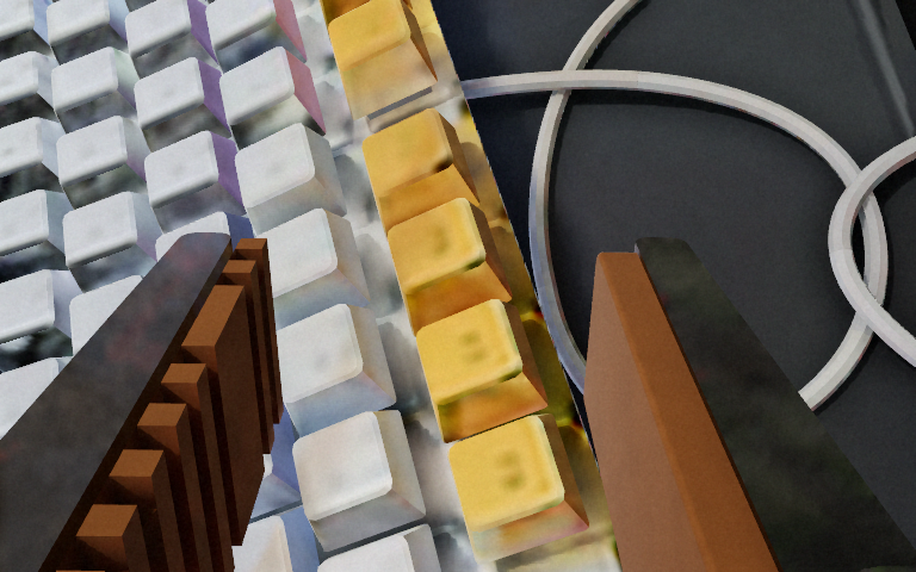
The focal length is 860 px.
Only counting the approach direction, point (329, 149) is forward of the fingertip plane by 0.089 metres.
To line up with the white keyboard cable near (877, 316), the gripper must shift right.
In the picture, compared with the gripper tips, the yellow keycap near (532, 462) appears lower.
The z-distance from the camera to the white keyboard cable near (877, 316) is 0.138 metres.
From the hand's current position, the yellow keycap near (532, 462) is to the right.
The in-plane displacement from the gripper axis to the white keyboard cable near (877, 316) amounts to 0.070 metres right and 0.033 metres down.
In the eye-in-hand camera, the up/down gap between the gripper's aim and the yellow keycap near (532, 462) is 0.037 metres down.
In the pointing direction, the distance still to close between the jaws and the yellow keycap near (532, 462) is 0.029 metres.
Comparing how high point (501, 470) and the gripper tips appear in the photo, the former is lower.
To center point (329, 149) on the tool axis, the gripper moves 0.021 metres left and 0.014 metres down.
